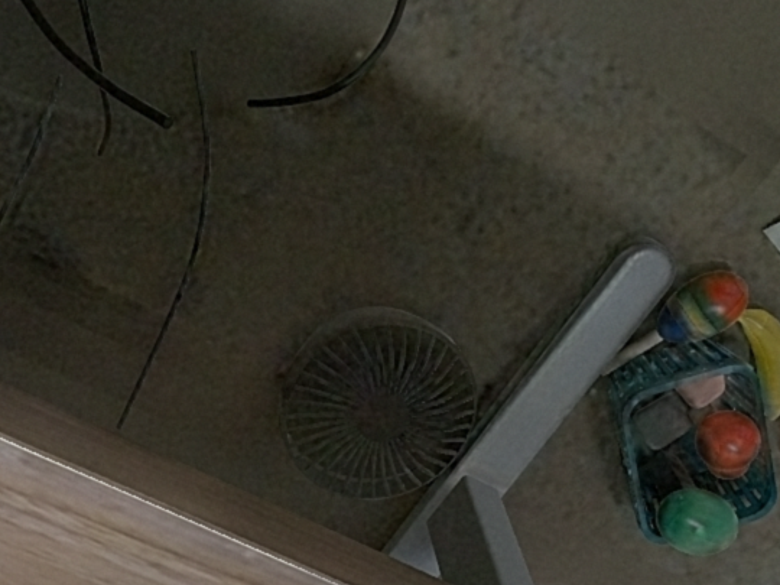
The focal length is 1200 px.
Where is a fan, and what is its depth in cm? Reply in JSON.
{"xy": [376, 367], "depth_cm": 124.0}
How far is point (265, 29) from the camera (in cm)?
110.0
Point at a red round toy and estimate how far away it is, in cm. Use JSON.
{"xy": [737, 434], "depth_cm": 122.8}
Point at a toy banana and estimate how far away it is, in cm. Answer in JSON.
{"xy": [761, 331], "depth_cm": 125.8}
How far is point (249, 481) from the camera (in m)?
1.382
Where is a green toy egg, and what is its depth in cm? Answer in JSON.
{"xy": [711, 522], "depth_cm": 125.3}
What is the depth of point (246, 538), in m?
0.328
